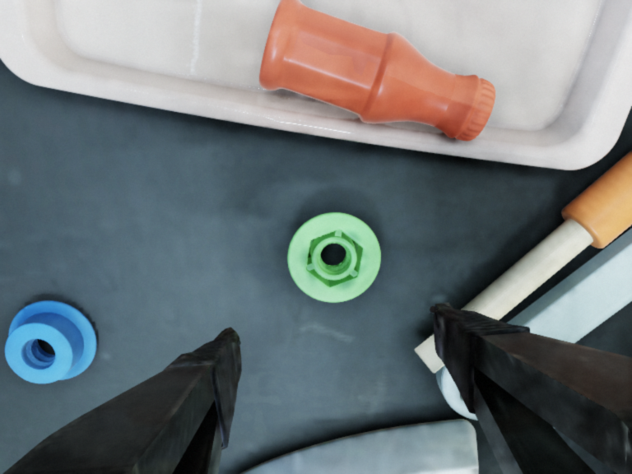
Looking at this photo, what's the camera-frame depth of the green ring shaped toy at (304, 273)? The green ring shaped toy at (304, 273) sits about 7.3 inches away.
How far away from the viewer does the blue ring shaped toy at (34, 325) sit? The blue ring shaped toy at (34, 325) sits about 7.4 inches away.
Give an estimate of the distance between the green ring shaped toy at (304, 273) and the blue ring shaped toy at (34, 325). Just about 4.0 inches.
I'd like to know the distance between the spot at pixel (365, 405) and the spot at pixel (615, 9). Around 6.9 inches, point to point.
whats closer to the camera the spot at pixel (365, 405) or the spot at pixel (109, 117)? The closer one is the spot at pixel (109, 117).
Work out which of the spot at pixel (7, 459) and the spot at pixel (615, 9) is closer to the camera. the spot at pixel (615, 9)
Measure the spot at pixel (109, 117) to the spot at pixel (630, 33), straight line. Roughly 7.2 inches in a straight line.
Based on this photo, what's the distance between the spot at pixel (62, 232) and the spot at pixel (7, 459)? About 4.2 inches apart.
